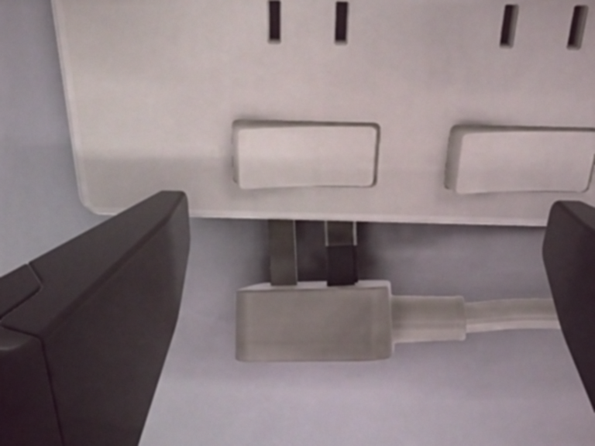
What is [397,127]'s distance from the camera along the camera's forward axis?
13.9 cm

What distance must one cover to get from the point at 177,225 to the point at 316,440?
0.13m

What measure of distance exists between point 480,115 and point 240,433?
0.12m

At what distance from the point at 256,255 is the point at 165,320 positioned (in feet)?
0.27

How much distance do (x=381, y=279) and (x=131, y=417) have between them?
10.4 cm

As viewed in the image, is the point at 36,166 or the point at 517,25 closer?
the point at 517,25

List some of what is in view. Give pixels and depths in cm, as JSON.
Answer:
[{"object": "power plug", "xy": [266, 325], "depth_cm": 15.2}]

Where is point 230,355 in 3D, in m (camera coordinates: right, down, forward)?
(-0.019, 0.038, 0.198)

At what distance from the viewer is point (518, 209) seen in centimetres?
14.6

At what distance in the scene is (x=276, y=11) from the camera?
5.23 inches

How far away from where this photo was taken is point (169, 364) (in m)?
0.20

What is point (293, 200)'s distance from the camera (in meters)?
0.15

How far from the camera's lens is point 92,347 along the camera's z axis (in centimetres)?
7.6

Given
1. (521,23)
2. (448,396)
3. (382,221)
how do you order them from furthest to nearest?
(448,396) → (382,221) → (521,23)

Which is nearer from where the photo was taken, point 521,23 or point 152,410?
point 521,23

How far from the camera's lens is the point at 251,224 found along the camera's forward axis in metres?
0.18

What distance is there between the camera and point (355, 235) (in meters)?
0.17

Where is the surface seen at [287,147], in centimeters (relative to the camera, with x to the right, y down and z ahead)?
(-0.2, -1.5, 14.0)
